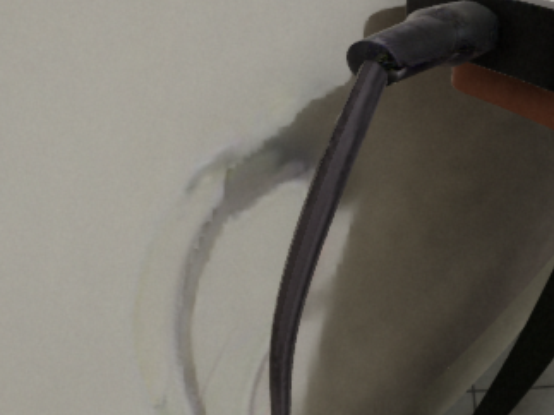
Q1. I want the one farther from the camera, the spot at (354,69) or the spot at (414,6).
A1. spot at (414,6)

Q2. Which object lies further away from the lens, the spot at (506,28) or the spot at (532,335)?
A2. spot at (532,335)

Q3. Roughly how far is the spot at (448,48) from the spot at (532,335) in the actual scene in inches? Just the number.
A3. 12.7

